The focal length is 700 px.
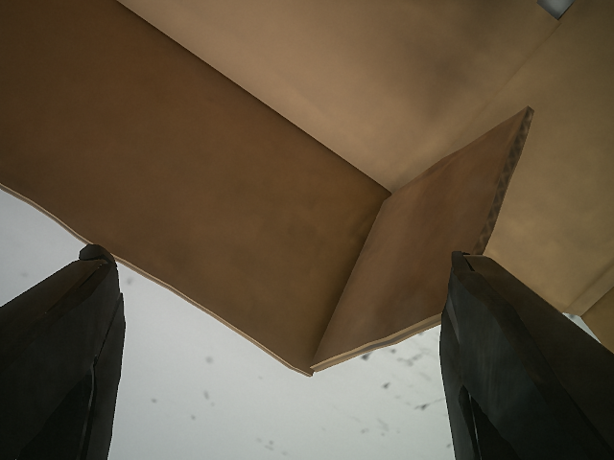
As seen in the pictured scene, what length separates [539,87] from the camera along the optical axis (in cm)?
14.6

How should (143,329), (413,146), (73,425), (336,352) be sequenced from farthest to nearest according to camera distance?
(143,329) → (413,146) → (336,352) → (73,425)

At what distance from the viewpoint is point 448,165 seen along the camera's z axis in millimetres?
134

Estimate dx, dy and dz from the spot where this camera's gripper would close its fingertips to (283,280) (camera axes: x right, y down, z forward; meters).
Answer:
(-0.001, 0.001, 0.048)

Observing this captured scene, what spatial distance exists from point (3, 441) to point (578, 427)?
44 mm

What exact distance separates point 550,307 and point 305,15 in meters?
0.093

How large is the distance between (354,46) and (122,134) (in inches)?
1.99

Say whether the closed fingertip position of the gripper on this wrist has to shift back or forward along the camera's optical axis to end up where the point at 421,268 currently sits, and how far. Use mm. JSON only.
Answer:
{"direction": "forward", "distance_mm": 24}

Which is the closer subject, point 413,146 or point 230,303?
point 230,303

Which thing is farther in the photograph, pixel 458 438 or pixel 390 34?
pixel 390 34

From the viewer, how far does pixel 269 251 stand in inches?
5.56

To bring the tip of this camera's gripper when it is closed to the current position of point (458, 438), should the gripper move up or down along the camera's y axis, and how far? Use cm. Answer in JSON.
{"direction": "down", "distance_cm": 1.7}

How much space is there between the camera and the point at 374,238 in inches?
5.84

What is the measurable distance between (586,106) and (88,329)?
4.51 inches

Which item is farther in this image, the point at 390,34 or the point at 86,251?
the point at 390,34

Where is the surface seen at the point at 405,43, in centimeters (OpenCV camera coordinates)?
(2.0, -3.8, 14.4)

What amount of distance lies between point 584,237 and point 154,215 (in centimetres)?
9.5

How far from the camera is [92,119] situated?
5.27 inches

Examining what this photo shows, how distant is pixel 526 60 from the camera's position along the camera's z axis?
0.472ft

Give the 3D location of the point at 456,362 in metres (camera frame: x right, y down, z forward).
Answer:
(0.018, 0.016, 0.087)

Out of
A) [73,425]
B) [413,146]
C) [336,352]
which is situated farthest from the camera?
[413,146]

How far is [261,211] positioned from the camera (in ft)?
0.470

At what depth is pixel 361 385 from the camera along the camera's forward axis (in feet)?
0.624

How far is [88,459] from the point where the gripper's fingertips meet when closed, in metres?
0.031

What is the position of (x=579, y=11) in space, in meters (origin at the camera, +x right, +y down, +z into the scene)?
(0.054, -0.043, 0.138)

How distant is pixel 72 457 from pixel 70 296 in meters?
0.019

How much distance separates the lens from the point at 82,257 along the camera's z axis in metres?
0.085
